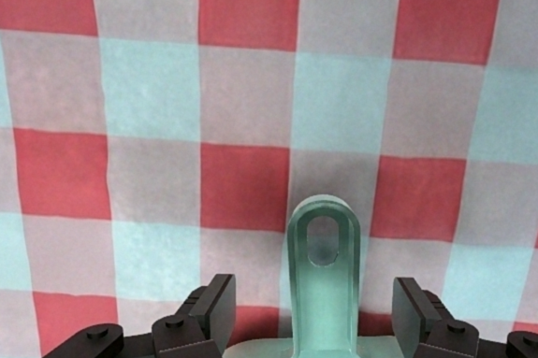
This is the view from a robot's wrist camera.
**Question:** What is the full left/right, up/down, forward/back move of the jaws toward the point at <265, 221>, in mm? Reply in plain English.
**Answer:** Travel 23 millimetres to the left, 23 millimetres up and 36 millimetres forward.

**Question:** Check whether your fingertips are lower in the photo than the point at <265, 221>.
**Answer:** Yes.

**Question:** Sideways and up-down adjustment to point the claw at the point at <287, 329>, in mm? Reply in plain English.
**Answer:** You'd go 13 millimetres to the left and 34 millimetres down.

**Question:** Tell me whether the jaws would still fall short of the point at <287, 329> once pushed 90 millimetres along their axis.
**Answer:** no

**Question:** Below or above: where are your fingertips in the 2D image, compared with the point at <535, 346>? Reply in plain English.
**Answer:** The fingertips appear above the point at <535, 346> in the 2D image.

